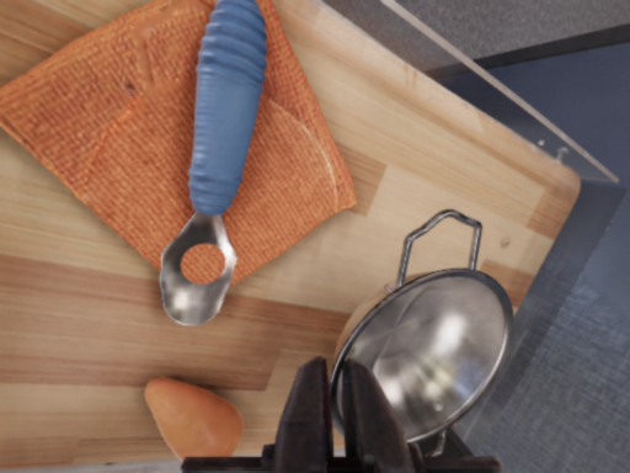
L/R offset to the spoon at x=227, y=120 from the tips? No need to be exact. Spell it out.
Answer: left by four centimetres
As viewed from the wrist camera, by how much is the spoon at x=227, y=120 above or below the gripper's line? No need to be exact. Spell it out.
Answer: up by eleven centimetres
